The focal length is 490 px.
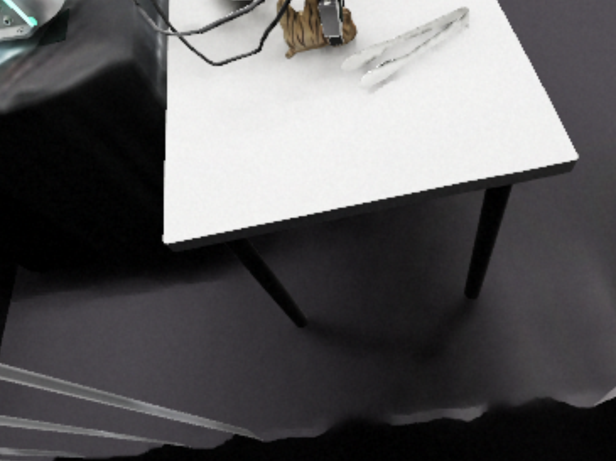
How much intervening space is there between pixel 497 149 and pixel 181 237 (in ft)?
1.57

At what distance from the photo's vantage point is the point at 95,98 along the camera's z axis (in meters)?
0.93

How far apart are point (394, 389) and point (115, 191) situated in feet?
2.81

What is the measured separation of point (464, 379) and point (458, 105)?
2.603ft

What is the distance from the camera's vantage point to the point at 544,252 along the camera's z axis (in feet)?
4.50

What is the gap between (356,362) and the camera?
53.23 inches

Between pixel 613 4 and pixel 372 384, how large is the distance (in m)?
1.50

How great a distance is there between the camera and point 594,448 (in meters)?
1.18

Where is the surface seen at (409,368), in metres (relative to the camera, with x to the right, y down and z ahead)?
(0.257, 0.349, 1.320)

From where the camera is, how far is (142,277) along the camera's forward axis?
1.59m

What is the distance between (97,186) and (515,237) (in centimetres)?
111.8

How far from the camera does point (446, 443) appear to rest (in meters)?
1.24

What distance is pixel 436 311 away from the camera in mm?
1365

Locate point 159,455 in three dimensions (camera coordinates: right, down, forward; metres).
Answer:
(-0.399, 0.591, 1.355)

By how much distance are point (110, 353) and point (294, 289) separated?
0.59 metres

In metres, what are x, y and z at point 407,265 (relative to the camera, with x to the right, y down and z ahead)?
(0.280, 0.095, 1.431)

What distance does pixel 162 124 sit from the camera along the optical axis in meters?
1.03

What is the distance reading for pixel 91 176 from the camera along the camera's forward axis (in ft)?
3.61
